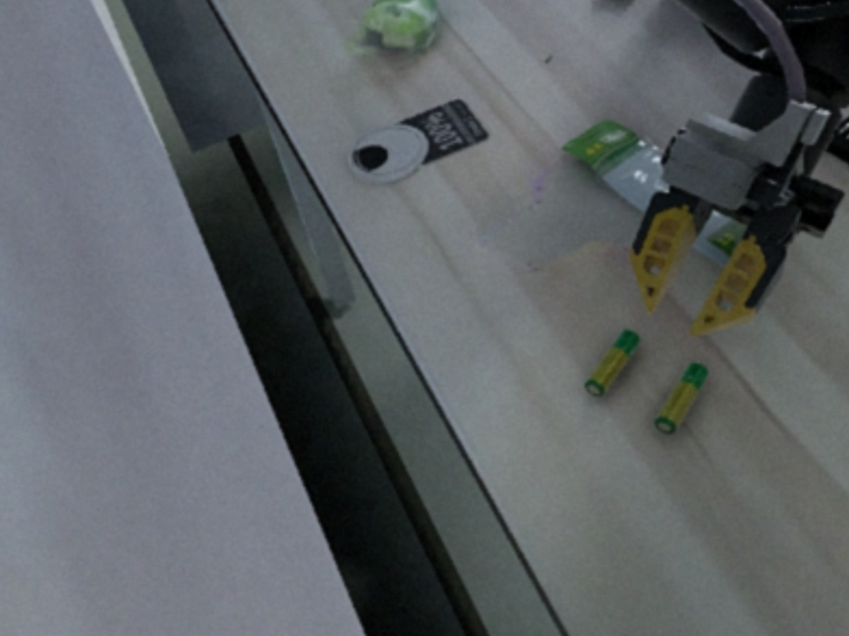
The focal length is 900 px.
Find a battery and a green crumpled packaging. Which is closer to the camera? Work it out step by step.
Battery: pixel (687, 394), depth ~ 54.4 cm
Green crumpled packaging: pixel (403, 9), depth ~ 78.6 cm
Depths: 54.4 < 78.6
Closer: battery
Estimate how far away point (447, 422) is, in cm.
58.8
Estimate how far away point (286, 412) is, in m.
1.51
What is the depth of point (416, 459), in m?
1.42
